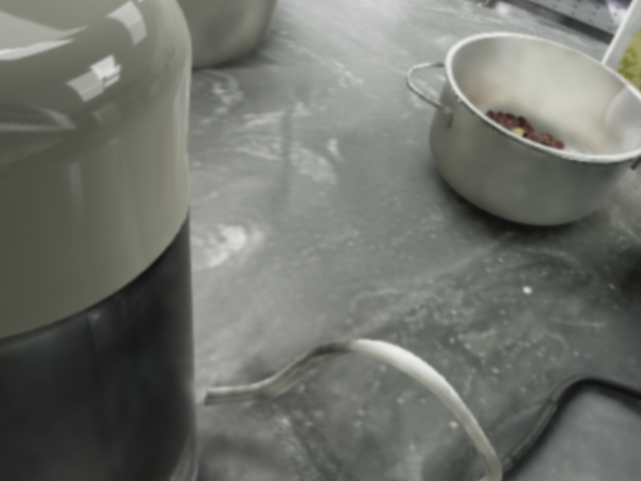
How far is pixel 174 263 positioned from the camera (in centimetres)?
13.7

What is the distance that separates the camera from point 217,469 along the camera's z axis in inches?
9.34

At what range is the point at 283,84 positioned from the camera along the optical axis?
0.411 meters

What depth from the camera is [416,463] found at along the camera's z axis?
24.9cm

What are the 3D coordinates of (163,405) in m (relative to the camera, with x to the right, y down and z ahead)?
(-0.037, 0.039, 0.161)

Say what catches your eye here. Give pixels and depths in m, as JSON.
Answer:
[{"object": "white power cord", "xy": [405, 360], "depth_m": 0.192}, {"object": "small steel pot", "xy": [567, 91], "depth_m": 0.398}, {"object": "black cord", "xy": [571, 381], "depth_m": 0.281}]

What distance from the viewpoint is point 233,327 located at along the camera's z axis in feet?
0.917

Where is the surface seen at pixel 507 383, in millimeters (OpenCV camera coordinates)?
(80, 61, 281)

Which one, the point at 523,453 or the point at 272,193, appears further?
the point at 272,193

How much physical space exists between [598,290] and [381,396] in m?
0.136

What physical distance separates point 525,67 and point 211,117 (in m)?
0.192

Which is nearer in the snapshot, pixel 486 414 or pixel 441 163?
pixel 486 414

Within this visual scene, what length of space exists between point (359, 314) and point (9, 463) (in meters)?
0.178

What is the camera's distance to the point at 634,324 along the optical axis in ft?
1.037

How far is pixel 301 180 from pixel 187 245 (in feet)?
0.681

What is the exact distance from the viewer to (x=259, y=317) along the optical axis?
0.935ft

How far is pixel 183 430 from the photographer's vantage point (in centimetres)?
18.5

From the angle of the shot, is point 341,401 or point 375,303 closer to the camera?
point 341,401
